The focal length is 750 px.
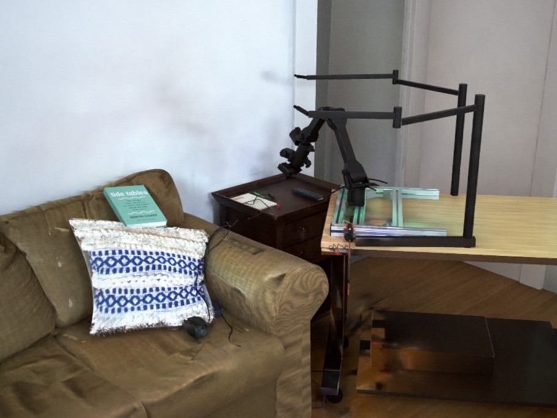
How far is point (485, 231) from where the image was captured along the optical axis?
9.077 feet

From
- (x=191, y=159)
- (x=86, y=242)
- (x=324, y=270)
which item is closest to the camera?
(x=86, y=242)

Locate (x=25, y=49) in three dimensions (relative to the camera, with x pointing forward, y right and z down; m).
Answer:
(2.638, -0.891, -0.563)

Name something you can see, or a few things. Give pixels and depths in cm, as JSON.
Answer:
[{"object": "dark brown furniture", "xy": [296, 235], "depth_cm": 318.8}, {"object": "green book", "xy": [138, 207], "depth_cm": 270.9}]

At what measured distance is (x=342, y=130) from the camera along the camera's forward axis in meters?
2.956

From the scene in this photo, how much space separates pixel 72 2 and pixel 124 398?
1.449 m

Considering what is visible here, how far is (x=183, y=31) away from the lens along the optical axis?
307.4 cm

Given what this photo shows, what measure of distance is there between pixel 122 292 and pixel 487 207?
4.884 ft

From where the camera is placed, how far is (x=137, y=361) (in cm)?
238.1

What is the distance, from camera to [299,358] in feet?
8.627

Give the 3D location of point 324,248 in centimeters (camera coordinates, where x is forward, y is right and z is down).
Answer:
(269.3, 16.5, 14.2)

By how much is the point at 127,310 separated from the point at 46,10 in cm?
110.0

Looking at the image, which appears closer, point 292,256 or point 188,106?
point 292,256

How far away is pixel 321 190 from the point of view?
135.69 inches

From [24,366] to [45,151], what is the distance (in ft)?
2.765

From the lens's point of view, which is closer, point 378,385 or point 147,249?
point 147,249

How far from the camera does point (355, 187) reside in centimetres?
290.9

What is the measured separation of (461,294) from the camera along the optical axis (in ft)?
12.923
